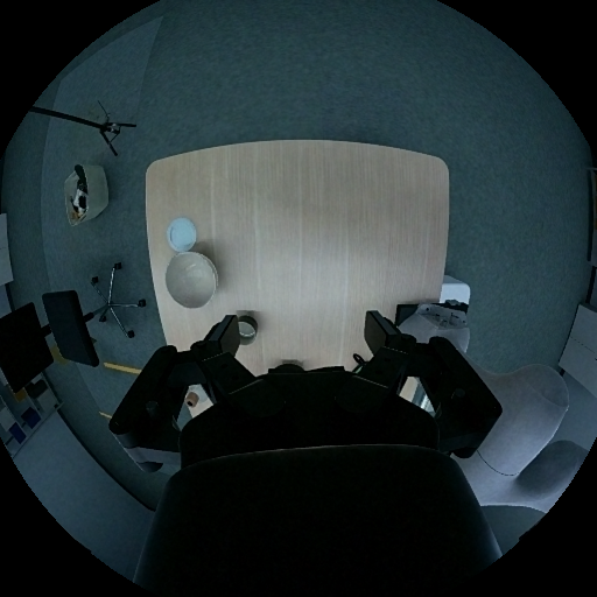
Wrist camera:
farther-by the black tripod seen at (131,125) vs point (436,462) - 0.836 meters
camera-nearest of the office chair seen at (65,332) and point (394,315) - point (394,315)
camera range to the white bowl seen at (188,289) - 0.455 meters
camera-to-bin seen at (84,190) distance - 0.767 meters
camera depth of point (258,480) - 0.022 meters
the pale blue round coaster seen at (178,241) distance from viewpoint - 0.437 meters
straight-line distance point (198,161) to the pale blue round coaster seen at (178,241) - 0.180 meters
